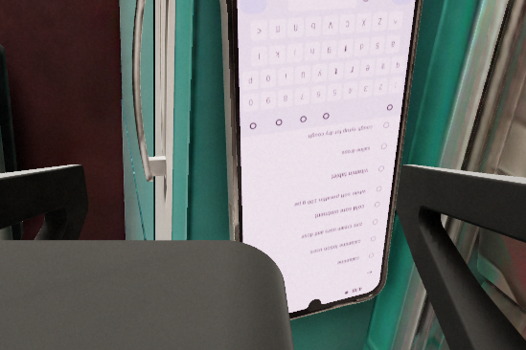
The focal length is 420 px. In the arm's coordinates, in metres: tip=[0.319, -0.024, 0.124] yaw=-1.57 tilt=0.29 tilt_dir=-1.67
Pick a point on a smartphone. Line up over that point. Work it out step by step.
Smartphone: at (327, 235)
Going straight down, the gripper lands at: (206, 126)
Gap right in the image: about 0.051 m
Gap up in the image: about -0.054 m
Image right, in the arm's axes = (cos(yaw), sin(yaw)) = (cos(-1.57), sin(-1.57)) = (0.001, -1.000)
Image up, in the arm's axes = (-sin(yaw), cos(yaw)) = (1.000, 0.001)
Move = gap right * image right + gap up * image up = 0.051 * (0.001, -1.000) + (-0.054) * (1.000, 0.001) = (-0.054, -0.051) m
New position = tip + move = (0.319, -0.024) + (-0.054, -0.051) = (0.265, -0.075) m
Length of the move = sqrt((-0.054)^2 + (-0.051)^2) = 0.074 m
Lined up to begin with (within 0.02 m)? 0.074 >= 0.02, so no
